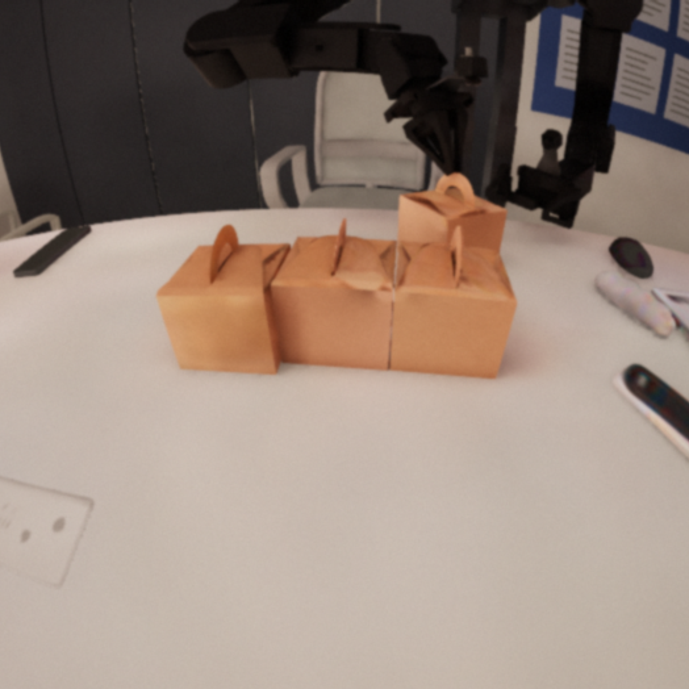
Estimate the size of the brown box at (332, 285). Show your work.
Actual span ≈ 12.0 cm
Edge pixels: (326, 366), (336, 235)
Span in the image = √((336 - 326)² + (366 - 235)²) = 131 px
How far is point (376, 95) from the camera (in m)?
1.40
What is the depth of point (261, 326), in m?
0.33
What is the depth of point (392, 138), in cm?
148.3
